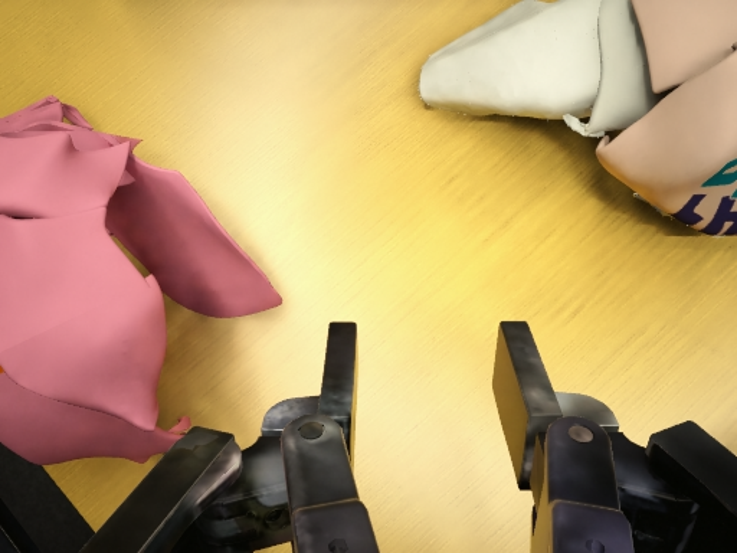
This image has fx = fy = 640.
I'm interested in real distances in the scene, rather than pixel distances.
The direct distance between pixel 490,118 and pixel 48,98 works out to 27 centimeters.
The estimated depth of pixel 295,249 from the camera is 40 centimeters.
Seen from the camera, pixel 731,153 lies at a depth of 29 centimeters.
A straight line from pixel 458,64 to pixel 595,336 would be 18 centimeters long.
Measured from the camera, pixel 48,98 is 38 centimeters away.
